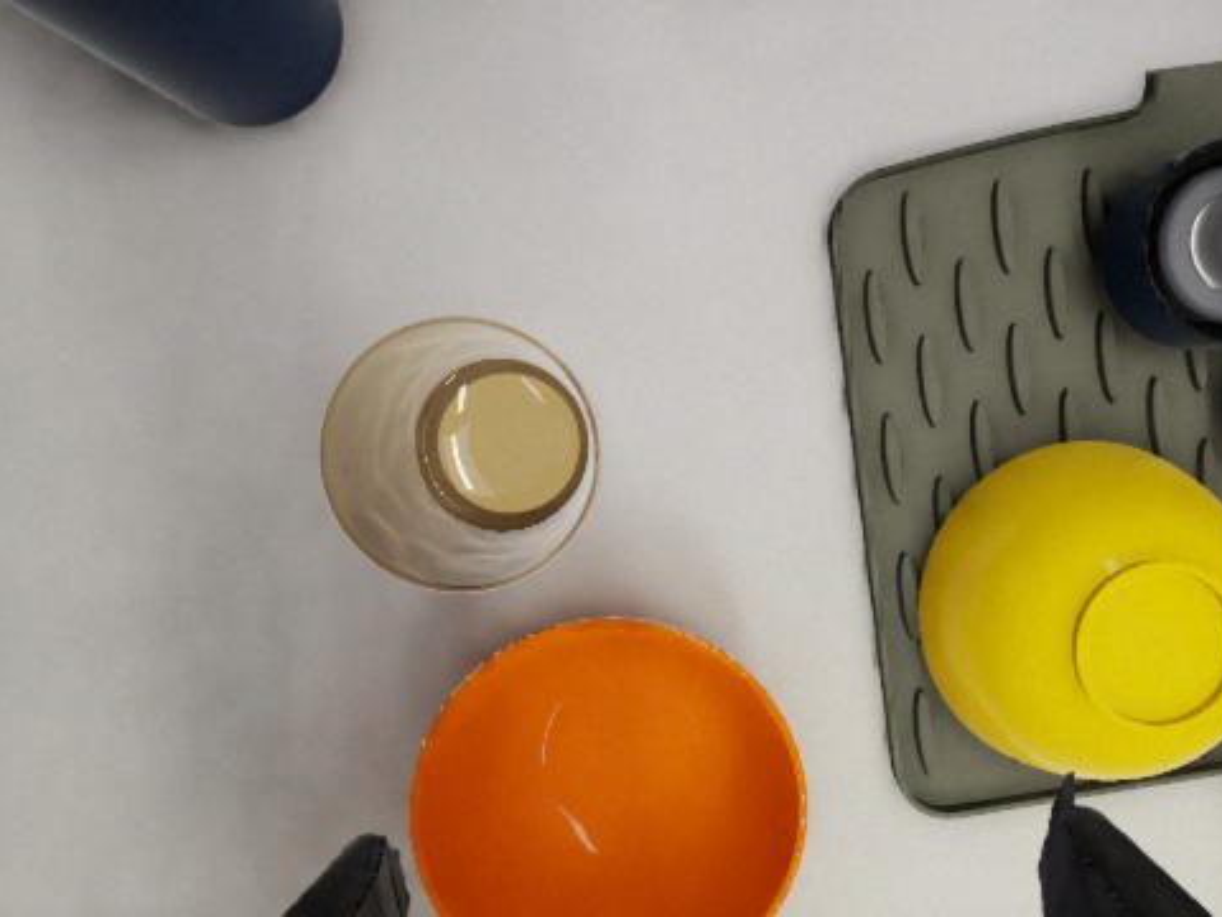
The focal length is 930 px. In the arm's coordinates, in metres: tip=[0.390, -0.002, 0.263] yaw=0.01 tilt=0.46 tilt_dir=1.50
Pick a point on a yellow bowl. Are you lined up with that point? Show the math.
Yellow bowl: at (1085, 638)
Where the gripper would land: (690, 535)
Gap right in the image: about 0.115 m
Gap up in the image: about -0.024 m
Image right, in the arm's axes = (cos(yaw), sin(yaw)) = (cos(0.01), sin(0.01)) = (1.000, 0.010)
Image up, in the arm's axes = (-sin(yaw), cos(yaw)) = (-0.010, 1.000)
Move = gap right * image right + gap up * image up = 0.115 * (1.000, 0.010) + (-0.024) * (-0.010, 1.000) = (0.115, -0.023) m
Target = tip + move = (0.390, -0.002) + (0.115, -0.023) = (0.505, -0.025) m
Distance to move = sqrt(0.115^2 + (-0.023)^2) = 0.117 m
Lined up (within 0.02 m)? 0.117 >= 0.02, so no
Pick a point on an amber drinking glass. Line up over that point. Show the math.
Amber drinking glass: at (469, 505)
Where the gripper would land: (690, 535)
Gap right in the image: about -0.075 m
Gap up in the image: about 0.013 m
Image right, in the arm's axes = (cos(yaw), sin(yaw)) = (cos(0.01), sin(0.01)) = (1.000, 0.010)
Image up, in the arm's axes = (-sin(yaw), cos(yaw)) = (-0.010, 1.000)
Move = gap right * image right + gap up * image up = -0.075 * (1.000, 0.010) + 0.013 * (-0.010, 1.000) = (-0.075, 0.012) m
Target = tip + move = (0.390, -0.002) + (-0.075, 0.012) = (0.315, 0.010) m
Distance to move = sqrt((-0.075)^2 + 0.012^2) = 0.076 m
Lined up before moving (within 0.02 m)? 0.076 >= 0.02, so no
